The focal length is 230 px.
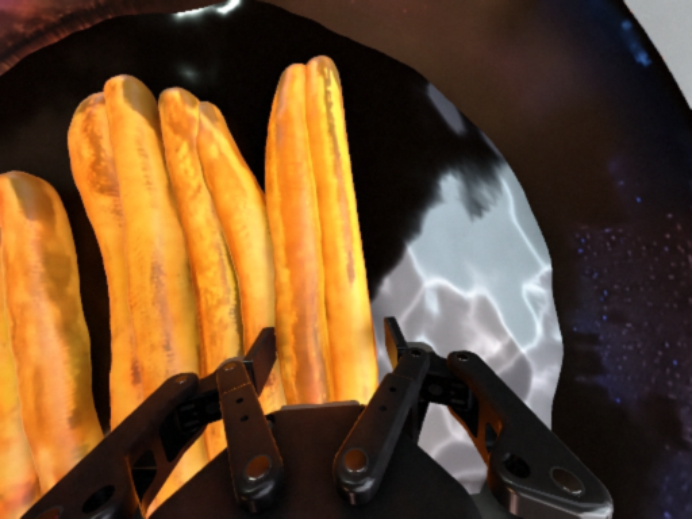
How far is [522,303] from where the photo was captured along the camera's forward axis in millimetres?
170

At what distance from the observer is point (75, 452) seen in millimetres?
154

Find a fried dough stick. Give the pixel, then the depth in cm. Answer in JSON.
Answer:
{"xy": [298, 206], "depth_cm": 14.3}

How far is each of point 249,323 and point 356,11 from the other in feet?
0.757

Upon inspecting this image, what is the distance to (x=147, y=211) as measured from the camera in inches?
5.65

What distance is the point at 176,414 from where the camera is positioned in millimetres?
99

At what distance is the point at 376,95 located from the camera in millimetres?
174

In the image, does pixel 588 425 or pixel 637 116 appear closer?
pixel 637 116

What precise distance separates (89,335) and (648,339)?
1.216 feet

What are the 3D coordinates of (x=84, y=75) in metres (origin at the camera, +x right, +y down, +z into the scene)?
(-0.201, -0.142, 0.180)

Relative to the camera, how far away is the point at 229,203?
148 millimetres

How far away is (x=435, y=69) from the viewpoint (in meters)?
0.170

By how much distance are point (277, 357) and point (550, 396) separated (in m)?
0.197

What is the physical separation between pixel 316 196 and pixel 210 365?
130 mm

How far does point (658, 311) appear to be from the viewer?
0.137m

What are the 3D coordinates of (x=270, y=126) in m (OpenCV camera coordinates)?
(-0.049, -0.087, 0.153)

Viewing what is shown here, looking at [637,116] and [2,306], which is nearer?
[637,116]

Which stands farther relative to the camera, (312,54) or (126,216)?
(312,54)
